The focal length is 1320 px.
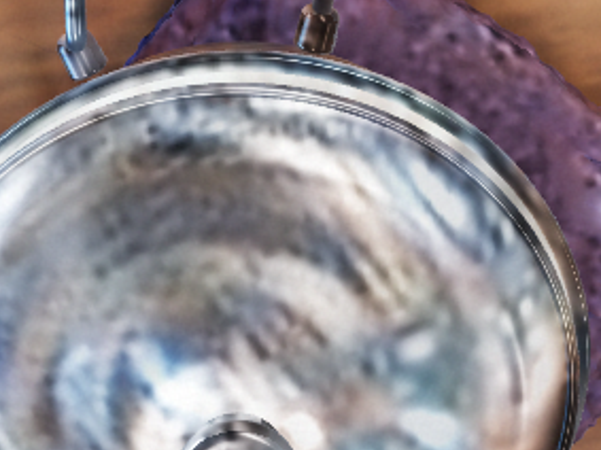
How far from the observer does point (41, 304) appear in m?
0.175

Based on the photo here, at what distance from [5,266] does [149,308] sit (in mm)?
20

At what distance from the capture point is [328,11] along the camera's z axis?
0.176 metres

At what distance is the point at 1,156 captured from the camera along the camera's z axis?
0.176 metres

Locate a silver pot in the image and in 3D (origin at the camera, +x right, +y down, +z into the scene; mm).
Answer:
(139, 77), at (-21, -19, 172)

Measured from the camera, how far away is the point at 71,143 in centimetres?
17.3

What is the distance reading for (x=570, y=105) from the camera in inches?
8.41

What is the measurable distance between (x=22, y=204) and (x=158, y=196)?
0.061 ft

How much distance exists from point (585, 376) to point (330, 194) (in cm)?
5.1

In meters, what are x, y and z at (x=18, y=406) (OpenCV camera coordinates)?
(-0.039, 0.025, 0.181)

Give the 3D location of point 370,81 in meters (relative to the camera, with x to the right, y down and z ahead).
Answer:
(0.009, -0.019, 0.173)

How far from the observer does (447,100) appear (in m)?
0.213

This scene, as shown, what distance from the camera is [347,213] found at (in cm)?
17.3

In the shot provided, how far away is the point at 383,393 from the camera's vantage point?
180 millimetres
